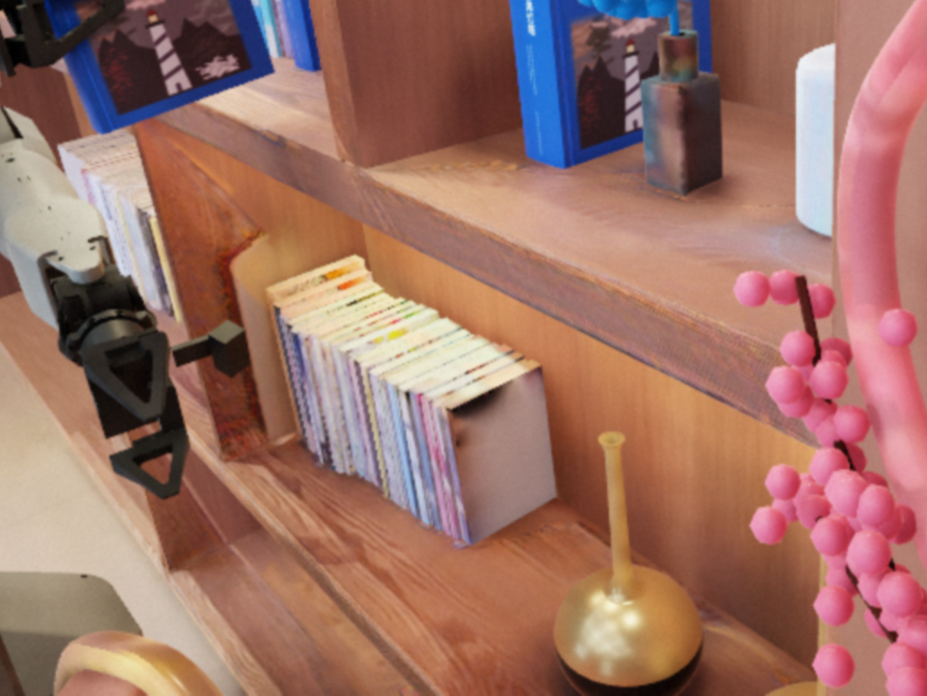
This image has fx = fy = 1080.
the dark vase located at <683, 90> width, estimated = 52 mm
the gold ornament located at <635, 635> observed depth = 1008 mm
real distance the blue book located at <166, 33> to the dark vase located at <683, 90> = 448 mm
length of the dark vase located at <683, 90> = 105 mm
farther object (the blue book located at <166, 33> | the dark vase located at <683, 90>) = the blue book
